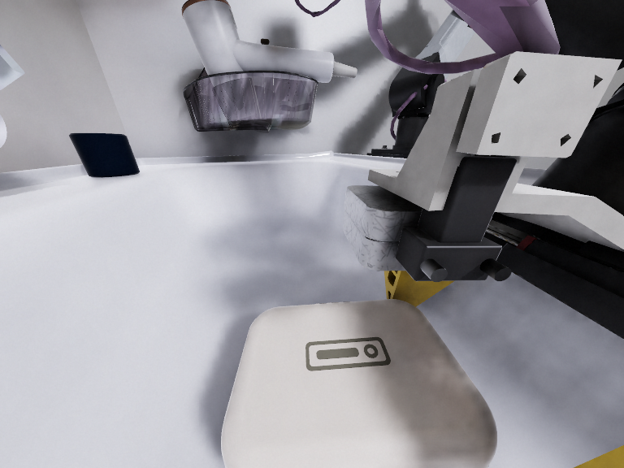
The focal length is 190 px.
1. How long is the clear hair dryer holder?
237 mm
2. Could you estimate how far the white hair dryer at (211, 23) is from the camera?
276 mm
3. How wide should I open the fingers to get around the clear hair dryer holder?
106 mm
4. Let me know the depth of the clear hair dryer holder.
329 mm
